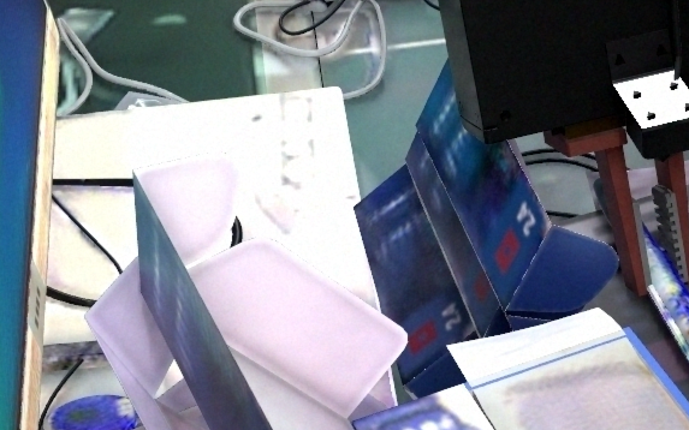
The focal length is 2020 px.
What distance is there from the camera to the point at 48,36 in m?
1.141

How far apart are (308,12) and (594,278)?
0.631 metres

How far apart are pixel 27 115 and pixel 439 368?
28.1cm

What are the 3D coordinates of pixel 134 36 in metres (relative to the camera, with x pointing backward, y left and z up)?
(-1.391, 0.145, 0.123)

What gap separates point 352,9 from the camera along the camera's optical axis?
1365mm

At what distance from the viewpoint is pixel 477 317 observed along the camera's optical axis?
2.819 feet

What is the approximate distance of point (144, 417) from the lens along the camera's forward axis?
56.6 centimetres

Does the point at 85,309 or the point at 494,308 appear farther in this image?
the point at 85,309

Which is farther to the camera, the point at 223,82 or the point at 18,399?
the point at 223,82

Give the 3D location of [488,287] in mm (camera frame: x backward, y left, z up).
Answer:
(-854, -61, -31)

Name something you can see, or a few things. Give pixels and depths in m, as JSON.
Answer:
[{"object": "white cord", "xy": [352, 12], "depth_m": 1.360}, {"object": "blue oval disc", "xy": [96, 422], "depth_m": 0.993}, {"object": "open blue box", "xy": [562, 279], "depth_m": 0.798}]

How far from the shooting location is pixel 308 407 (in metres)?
0.640

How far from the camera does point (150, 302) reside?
1.930ft

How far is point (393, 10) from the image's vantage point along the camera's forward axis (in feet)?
4.546

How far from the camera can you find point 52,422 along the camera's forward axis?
3.265ft

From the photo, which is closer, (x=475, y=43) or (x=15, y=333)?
(x=475, y=43)

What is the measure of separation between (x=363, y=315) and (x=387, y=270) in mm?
328

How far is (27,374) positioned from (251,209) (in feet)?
0.800
